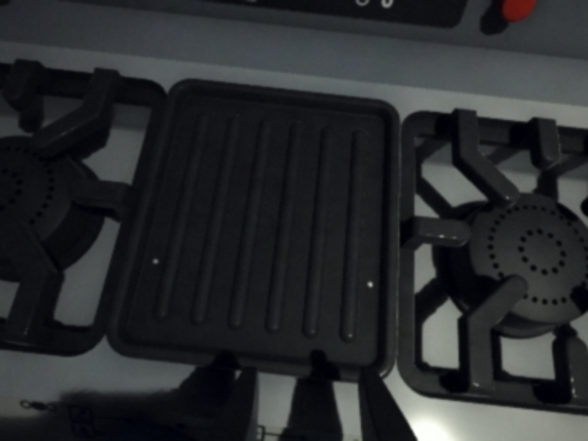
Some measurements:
Operator: Let me know whether the spot at (108, 254) is farther from the camera than 38 cm.
Robot: Nope.
Operator: camera to the spot at (83, 328) distance pls
[centimetres]
Robot: 18.0 cm.
Operator: Say which is nearer to the lens: the spot at (171, 390) or the spot at (393, 54).
Robot: The spot at (171, 390).
Operator: What distance separates the spot at (247, 72) from the camera (centimetres)?
Robot: 19.3 cm.
Operator: Would you say the spot at (98, 51) sits under 36 cm away from the camera?
Robot: Yep.
Operator: The spot at (43, 22) closer than 8.6 cm to the lens?
Robot: Nope.
Operator: Can you measure the spot at (83, 328) to the spot at (393, 54) (centimetres)?
Robot: 19.5 cm.
